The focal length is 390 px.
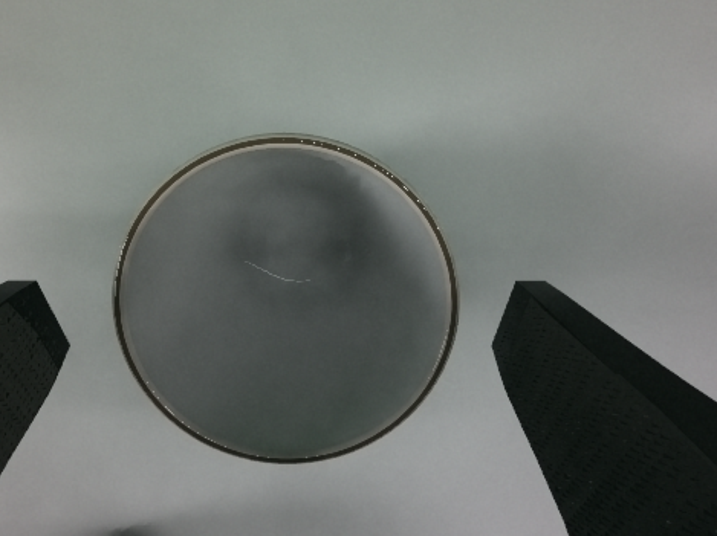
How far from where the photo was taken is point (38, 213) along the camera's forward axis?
13.8 cm

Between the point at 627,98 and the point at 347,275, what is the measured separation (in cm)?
12.4

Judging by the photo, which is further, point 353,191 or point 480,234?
point 480,234

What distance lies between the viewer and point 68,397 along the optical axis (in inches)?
6.27

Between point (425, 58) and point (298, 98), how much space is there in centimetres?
4.9

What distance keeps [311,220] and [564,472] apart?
0.10m

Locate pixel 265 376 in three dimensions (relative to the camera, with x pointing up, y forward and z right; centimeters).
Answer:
(-3.1, 11.6, -2.8)

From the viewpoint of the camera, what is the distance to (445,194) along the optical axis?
15.5cm

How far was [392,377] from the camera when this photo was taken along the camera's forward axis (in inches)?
3.99

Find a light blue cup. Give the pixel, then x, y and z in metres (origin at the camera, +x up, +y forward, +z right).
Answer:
(239,284), at (-0.006, 0.139, -0.044)

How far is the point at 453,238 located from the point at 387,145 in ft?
0.15

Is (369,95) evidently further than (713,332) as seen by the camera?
No

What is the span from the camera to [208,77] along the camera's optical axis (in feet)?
0.43

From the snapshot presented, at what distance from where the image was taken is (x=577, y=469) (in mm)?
72

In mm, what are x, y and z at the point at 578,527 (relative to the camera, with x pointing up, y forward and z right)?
(-41, 72, 35)

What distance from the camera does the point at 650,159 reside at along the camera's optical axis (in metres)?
0.16

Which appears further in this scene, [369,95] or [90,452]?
[90,452]

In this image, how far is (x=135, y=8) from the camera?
4.85 inches
